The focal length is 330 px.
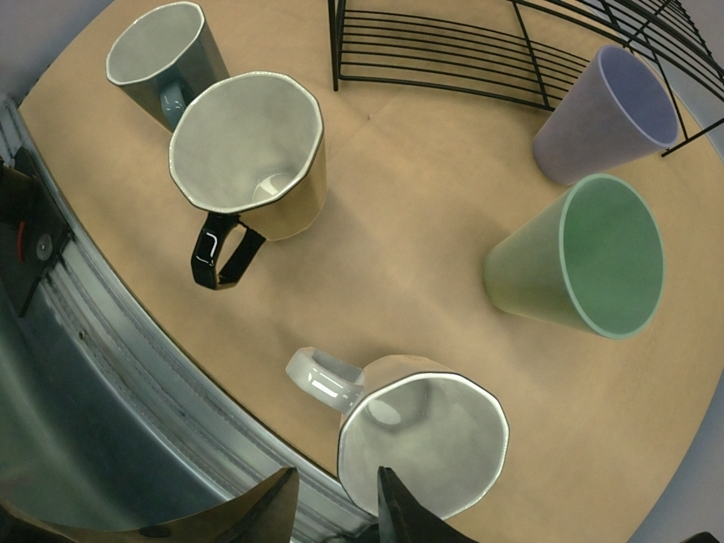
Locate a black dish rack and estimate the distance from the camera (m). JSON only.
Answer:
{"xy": [334, 23], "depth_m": 0.188}

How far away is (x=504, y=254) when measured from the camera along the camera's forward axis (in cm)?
20.7

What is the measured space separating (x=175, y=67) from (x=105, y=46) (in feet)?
1.05

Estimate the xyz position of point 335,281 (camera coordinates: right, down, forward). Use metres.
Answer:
(-0.020, 0.008, 0.255)

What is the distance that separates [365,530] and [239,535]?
24.6cm

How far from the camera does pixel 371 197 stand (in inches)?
10.35

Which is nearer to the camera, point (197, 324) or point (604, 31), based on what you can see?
point (197, 324)

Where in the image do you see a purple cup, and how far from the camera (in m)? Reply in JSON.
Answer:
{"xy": [591, 126], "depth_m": 0.178}

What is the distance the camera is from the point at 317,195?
0.625 ft

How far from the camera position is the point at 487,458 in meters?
0.14

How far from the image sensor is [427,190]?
10.45 inches

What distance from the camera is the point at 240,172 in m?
0.23

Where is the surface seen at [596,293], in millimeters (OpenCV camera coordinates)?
(162, 15, 186)

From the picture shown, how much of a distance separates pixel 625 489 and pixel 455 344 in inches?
12.37

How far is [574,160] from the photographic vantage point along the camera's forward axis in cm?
22.1

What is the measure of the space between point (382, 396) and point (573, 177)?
9.85 inches

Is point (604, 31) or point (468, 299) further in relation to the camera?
point (604, 31)

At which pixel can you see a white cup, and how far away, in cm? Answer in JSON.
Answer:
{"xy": [457, 456], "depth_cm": 17.1}

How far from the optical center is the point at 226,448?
238 mm

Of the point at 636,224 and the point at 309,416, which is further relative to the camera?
the point at 309,416

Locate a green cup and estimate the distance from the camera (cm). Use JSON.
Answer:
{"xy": [593, 263], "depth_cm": 19.5}
